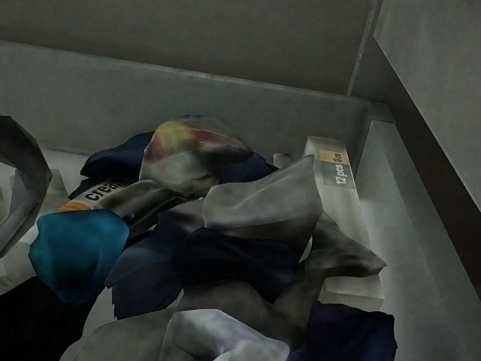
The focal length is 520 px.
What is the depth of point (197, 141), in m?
0.314
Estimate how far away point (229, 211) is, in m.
0.229
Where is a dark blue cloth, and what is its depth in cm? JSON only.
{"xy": [213, 250], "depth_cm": 21.1}
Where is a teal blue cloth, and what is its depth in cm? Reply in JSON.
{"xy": [62, 250], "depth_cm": 23.0}
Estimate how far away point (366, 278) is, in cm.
23.5
